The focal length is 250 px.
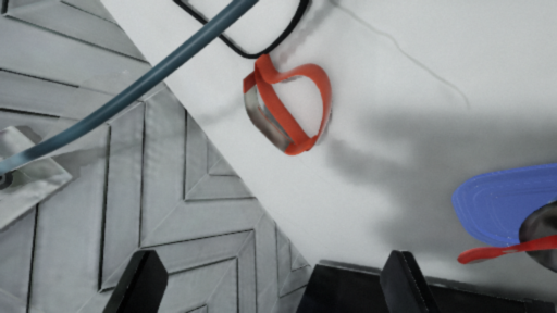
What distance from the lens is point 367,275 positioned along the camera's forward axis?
1.481ft

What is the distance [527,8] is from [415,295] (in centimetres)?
20.2

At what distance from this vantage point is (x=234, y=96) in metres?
0.342

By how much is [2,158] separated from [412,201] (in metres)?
0.460

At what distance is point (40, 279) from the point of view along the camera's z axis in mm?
268

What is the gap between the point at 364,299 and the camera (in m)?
0.421

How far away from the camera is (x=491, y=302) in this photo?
329 millimetres

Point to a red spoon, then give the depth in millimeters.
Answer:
(481, 253), 240 millimeters

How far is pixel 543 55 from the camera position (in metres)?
0.172

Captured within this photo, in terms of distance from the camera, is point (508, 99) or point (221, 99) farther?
point (221, 99)

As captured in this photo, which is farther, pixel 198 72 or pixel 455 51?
pixel 198 72

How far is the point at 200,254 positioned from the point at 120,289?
358mm

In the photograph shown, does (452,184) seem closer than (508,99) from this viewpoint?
No

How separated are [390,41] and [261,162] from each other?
10.31 inches

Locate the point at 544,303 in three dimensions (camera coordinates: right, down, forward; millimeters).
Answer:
(322, 178, 300)

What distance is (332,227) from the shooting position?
44.5 centimetres

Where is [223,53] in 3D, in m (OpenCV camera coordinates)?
(-0.067, -0.125, 0.302)

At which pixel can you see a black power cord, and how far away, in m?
[292,25], 0.233 m

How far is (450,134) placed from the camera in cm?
23.7
